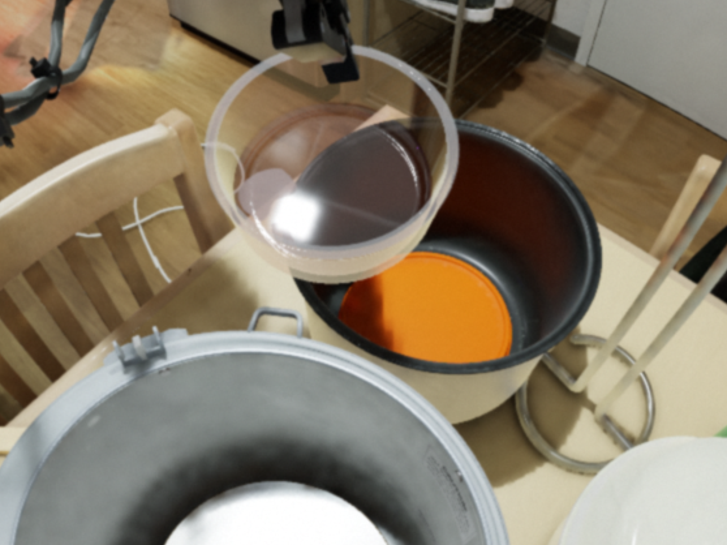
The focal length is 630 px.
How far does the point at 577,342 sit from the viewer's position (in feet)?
1.844

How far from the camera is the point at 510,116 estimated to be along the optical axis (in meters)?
1.918

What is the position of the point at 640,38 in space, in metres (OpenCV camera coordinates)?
(0.946, -0.773, 1.880)

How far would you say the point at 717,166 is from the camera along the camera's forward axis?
57.7 cm

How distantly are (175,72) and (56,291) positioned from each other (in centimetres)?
161.4

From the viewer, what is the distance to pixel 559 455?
49.5 cm

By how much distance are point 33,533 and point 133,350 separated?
11.4 centimetres

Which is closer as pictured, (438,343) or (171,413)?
(171,413)

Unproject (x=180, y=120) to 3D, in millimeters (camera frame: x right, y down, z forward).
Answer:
(-180, -149, 587)

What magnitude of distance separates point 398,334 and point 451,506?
0.251m

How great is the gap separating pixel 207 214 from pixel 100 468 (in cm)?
37.9

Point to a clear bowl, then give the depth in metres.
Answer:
(339, 192), 0.416 metres

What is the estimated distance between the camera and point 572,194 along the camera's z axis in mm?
481

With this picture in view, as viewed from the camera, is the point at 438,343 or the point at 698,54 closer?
the point at 438,343

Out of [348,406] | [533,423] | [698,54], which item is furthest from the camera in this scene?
[698,54]

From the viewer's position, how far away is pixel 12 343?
139.0 centimetres

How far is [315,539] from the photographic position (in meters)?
0.397

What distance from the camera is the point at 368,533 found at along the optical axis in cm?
40.2
